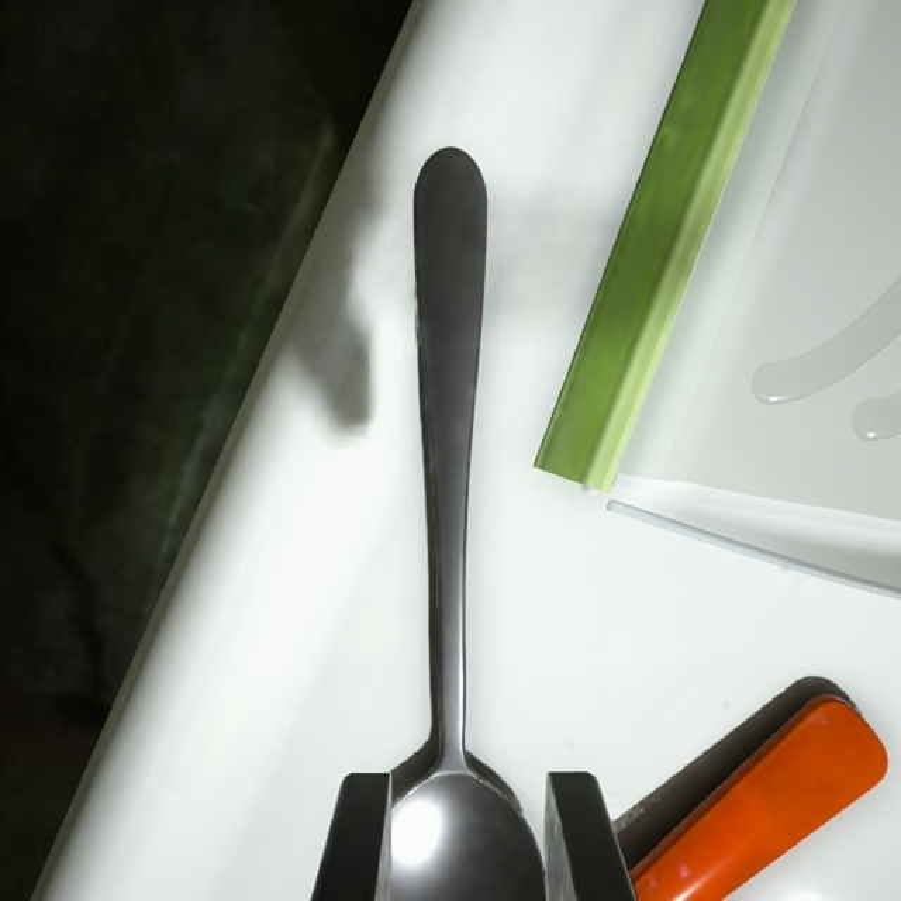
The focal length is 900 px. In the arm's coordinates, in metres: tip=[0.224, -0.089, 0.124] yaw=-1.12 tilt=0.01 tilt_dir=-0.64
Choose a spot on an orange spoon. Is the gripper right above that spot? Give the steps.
Orange spoon: pixel (784, 807)
Where the gripper would land: (461, 667)
Error right in the image ≈ 0.066 m
Error up in the image ≈ -0.029 m
Image right, in the arm's axes = (cos(yaw), sin(yaw)) = (cos(-1.12), sin(-1.12)) = (0.436, -0.900)
Image up, in the arm's axes = (-sin(yaw), cos(yaw)) = (0.900, 0.436)
Move = error right * image right + error up * image up = 0.066 * (0.436, -0.900) + (-0.029) * (0.900, 0.436) = (0.003, -0.072) m
New position = tip + move = (0.224, -0.089) + (0.003, -0.072) = (0.227, -0.161) m
Distance to move = sqrt(0.003^2 + (-0.072)^2) = 0.072 m
Lined up (within 0.02 m)? 0.072 >= 0.02, so no
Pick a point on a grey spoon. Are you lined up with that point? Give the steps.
Grey spoon: pixel (483, 843)
Where the gripper would land: (461, 667)
Error right in the image ≈ 0.005 m
Error up in the image ≈ -0.040 m
Image right, in the arm's axes = (cos(yaw), sin(yaw)) = (cos(-1.12), sin(-1.12)) = (0.436, -0.900)
Image up, in the arm's axes = (-sin(yaw), cos(yaw)) = (0.900, 0.436)
Move = error right * image right + error up * image up = 0.005 * (0.436, -0.900) + (-0.040) * (0.900, 0.436) = (-0.034, -0.022) m
New position = tip + move = (0.224, -0.089) + (-0.034, -0.022) = (0.190, -0.111) m
Distance to move = sqrt((-0.034)^2 + (-0.022)^2) = 0.040 m
Lined up (within 0.02 m)? 0.040 >= 0.02, so no
